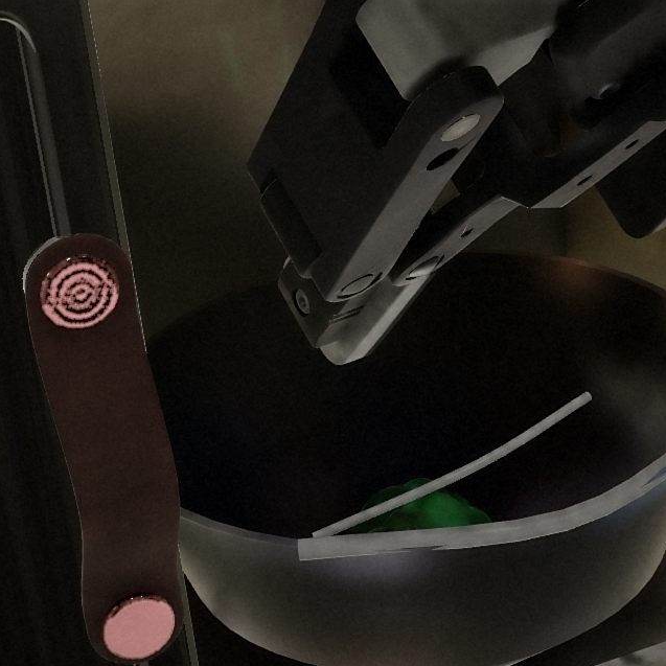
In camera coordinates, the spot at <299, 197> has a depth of 10.8 in.
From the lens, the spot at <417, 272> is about 11.6 in away.
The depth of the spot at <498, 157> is 11.1 in.
